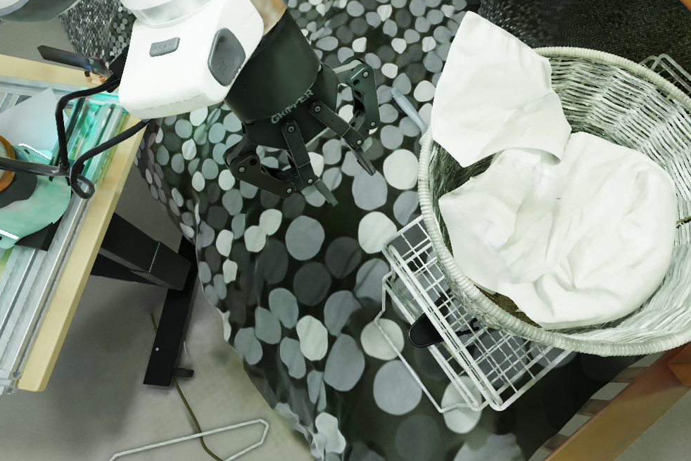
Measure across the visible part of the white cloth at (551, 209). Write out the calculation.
True size ≈ 25.7 cm
Endpoints: (434, 98), (646, 300)
Size in pixels = √((646 − 434)² + (300 − 98)²) = 293 px
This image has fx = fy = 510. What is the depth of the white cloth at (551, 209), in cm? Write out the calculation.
Distance from the camera = focal length × true size / size in pixels = 510 × 25.7 / 293 = 44.7 cm
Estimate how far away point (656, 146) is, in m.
0.516
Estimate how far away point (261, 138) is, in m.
0.388
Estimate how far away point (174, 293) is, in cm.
161.7
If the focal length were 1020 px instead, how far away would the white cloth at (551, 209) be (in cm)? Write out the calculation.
Distance from the camera = focal length × true size / size in pixels = 1020 × 25.7 / 293 = 89.5 cm
